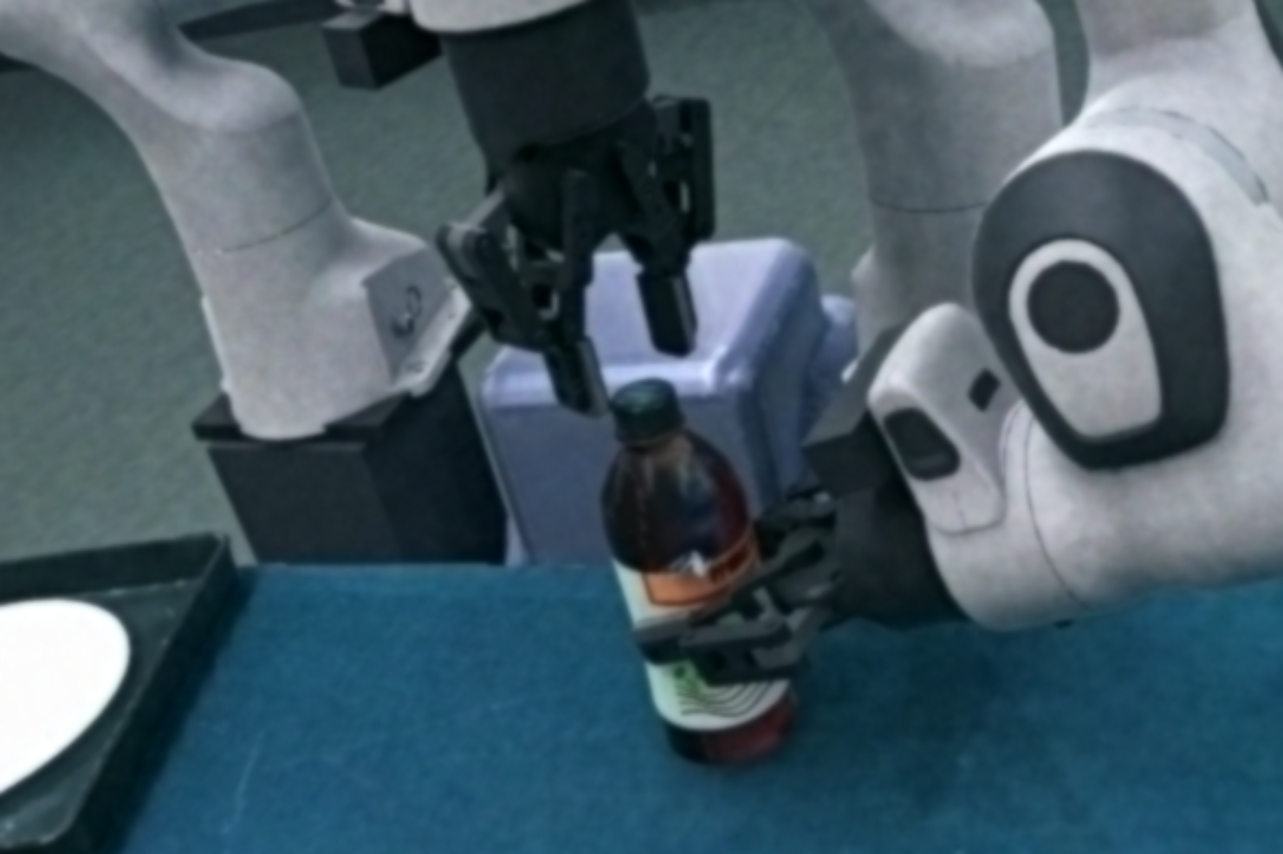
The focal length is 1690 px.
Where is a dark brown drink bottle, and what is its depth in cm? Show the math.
Location: (670, 510)
Edge pixels: (602, 532), (745, 494)
Size in the image = √((745 - 602)² + (532 - 494)²) = 148 px
Physical size ≈ 6.6 cm
Depth = focal length × physical size / size in the image = 1690 × 6.6 / 148 = 75.4 cm
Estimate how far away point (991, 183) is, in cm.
89.6
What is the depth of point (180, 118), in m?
1.08
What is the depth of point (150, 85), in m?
1.07
